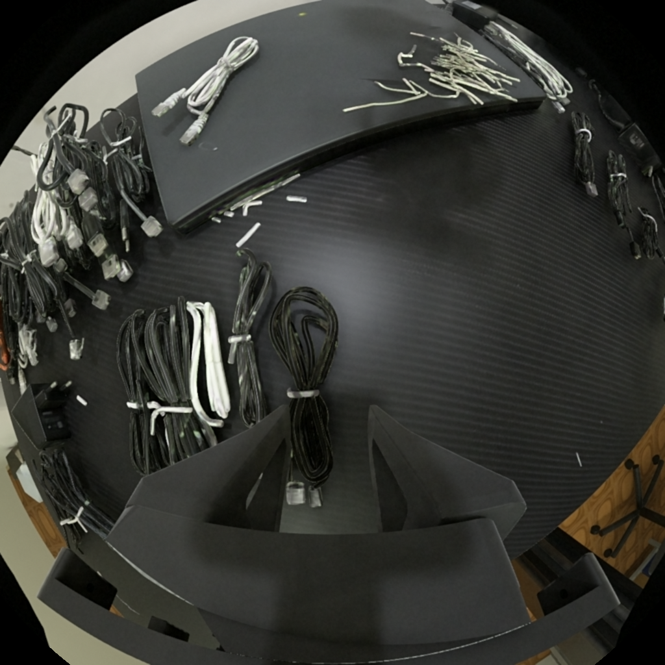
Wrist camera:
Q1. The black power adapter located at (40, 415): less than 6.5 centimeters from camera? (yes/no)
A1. No

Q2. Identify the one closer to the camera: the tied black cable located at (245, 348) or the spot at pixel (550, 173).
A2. The tied black cable located at (245, 348)

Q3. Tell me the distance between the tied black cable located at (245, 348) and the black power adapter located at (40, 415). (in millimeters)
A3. 197 millimeters

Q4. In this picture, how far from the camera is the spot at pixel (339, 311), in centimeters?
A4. 17.3 centimeters

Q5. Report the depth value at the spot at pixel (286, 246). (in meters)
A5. 0.177 meters

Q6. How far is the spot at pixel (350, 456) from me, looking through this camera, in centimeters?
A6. 16.6 centimeters

